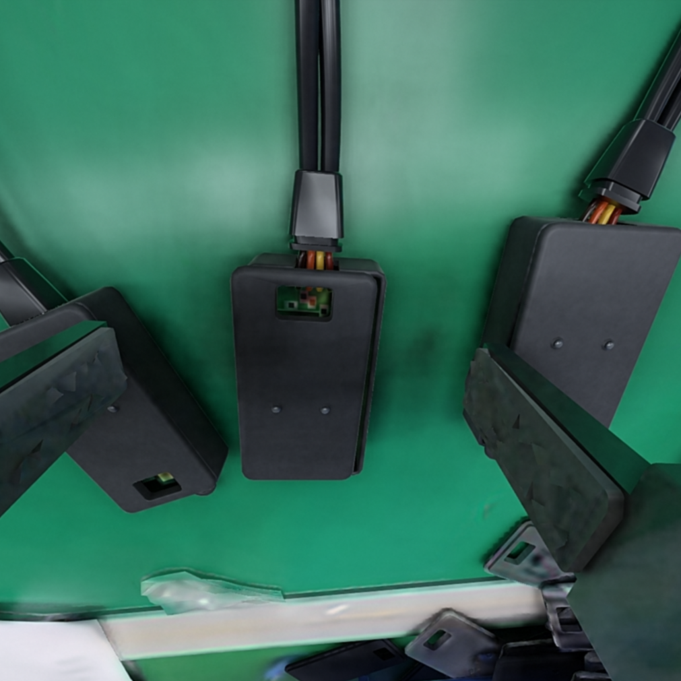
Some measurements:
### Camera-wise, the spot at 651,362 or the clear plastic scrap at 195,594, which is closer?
the spot at 651,362

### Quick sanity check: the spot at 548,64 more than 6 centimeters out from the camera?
yep

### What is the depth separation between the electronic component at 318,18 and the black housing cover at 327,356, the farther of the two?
2.7 centimeters

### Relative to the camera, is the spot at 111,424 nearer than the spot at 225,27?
nope

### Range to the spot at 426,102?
8.0 centimeters

